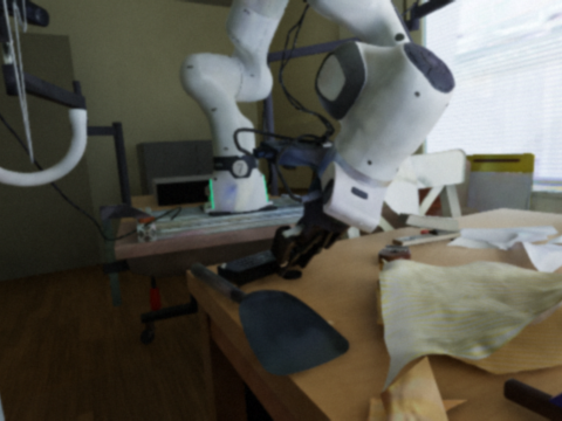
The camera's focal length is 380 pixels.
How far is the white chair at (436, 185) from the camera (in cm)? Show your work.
Real size ≈ 12.6 cm
Endpoints: (418, 188), (463, 182)
Size in pixels = √((463 − 418)² + (188 − 182)²) = 45 px
Depth = focal length × real size / size in pixels = 380 × 12.6 / 45 = 106.4 cm
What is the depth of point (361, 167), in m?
0.430
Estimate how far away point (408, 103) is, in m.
0.381
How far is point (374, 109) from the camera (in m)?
0.401
